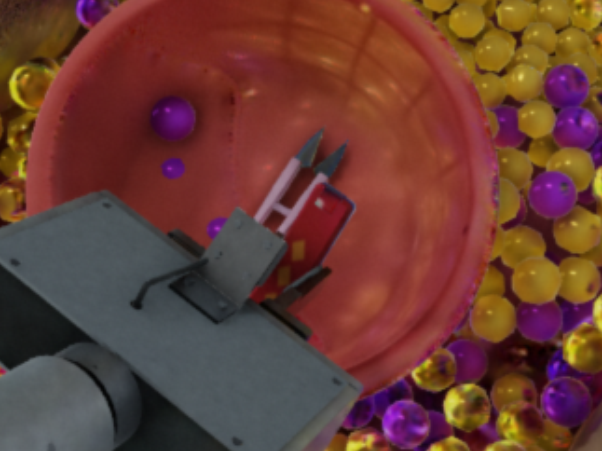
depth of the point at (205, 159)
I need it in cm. Approx. 68.1 centimetres
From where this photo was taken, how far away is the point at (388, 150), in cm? Approx. 68.2 centimetres
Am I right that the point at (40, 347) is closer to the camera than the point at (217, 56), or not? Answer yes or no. Yes
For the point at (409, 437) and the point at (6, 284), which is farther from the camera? The point at (409, 437)
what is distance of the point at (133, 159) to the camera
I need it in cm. Approx. 67.1 centimetres
